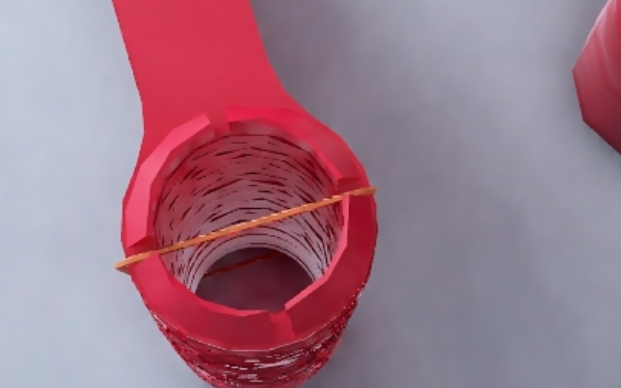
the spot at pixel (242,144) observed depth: 17.2 cm
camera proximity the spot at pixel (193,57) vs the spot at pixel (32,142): The spot at pixel (193,57)
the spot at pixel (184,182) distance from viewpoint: 17.5 cm
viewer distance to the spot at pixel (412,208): 24.9 cm
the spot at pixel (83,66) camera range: 25.5 cm
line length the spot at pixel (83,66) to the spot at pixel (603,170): 12.0 cm
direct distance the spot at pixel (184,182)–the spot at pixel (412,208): 8.6 cm
